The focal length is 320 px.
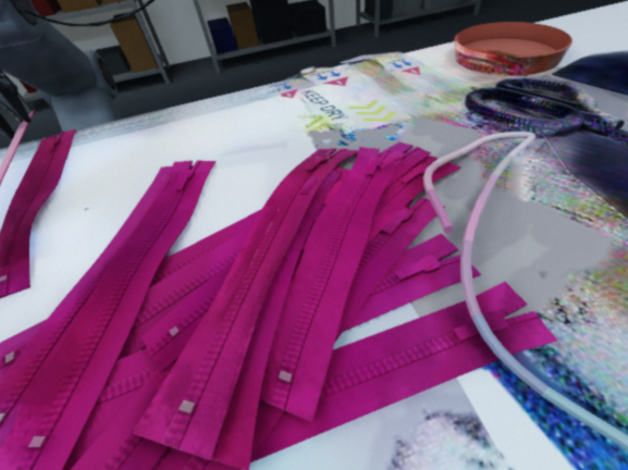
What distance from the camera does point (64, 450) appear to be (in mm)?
128

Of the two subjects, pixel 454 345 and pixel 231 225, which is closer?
pixel 454 345

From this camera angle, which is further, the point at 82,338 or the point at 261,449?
the point at 82,338

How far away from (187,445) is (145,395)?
0.036 meters

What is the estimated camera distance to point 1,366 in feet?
0.533

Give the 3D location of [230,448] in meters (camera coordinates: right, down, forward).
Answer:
(-0.031, 0.080, 0.119)

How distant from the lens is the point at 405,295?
0.535 ft

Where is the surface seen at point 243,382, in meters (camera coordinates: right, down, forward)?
(-0.030, 0.062, 0.134)

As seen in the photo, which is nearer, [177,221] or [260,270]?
[260,270]

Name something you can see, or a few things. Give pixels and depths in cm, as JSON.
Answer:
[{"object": "pink zipper", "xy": [186, 398], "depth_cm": 12.8}]

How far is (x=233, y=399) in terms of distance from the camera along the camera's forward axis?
130 millimetres

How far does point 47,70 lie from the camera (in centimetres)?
87.0

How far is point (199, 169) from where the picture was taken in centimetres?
26.3

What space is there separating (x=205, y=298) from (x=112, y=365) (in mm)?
50

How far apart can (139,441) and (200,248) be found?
0.347ft

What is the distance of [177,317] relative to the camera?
0.161 m

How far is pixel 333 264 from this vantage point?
0.171 m
